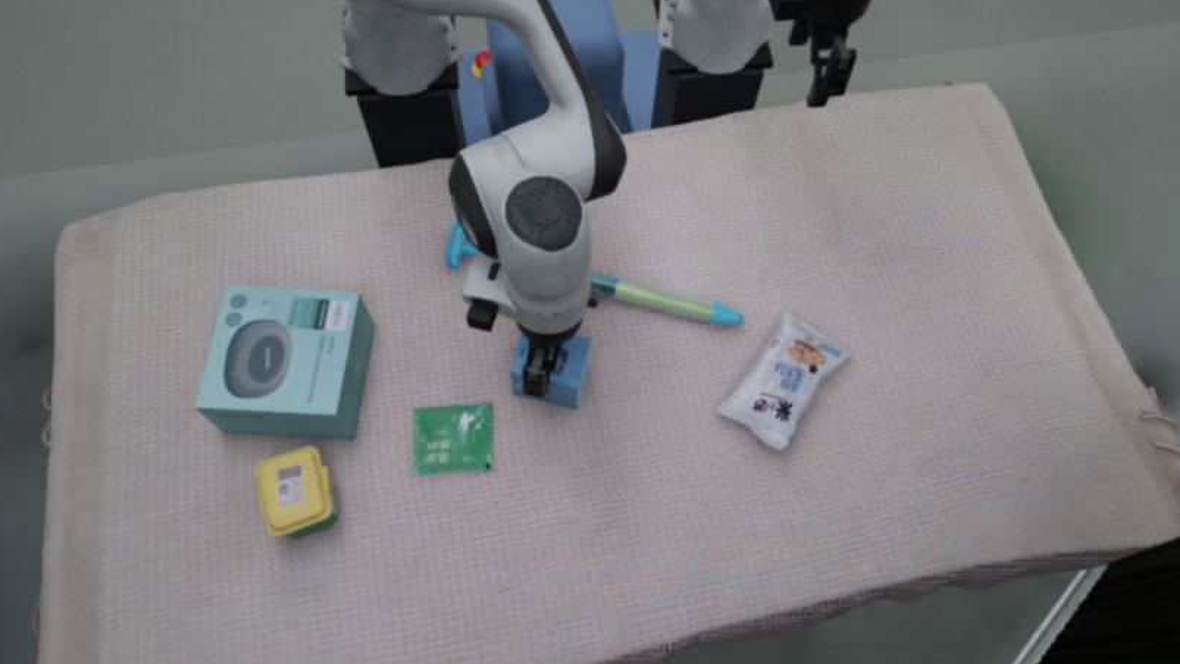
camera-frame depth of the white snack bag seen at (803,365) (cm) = 114
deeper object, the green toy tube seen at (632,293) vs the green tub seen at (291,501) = green toy tube
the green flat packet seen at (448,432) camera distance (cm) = 110
